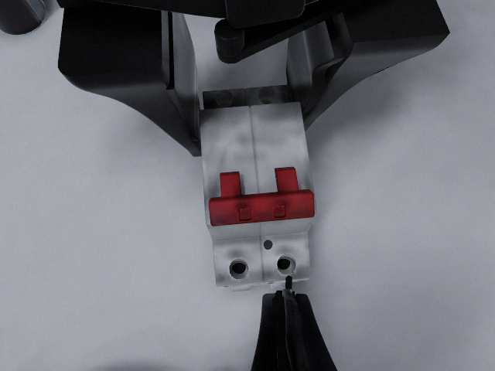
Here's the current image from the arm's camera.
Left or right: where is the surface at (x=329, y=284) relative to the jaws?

Right

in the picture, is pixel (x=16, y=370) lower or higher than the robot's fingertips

Lower

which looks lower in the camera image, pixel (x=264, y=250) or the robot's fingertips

The robot's fingertips

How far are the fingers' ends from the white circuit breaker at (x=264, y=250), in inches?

0.9 inches

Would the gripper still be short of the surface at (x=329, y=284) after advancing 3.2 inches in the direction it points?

No

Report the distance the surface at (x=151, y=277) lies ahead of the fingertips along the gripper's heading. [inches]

1.6 inches

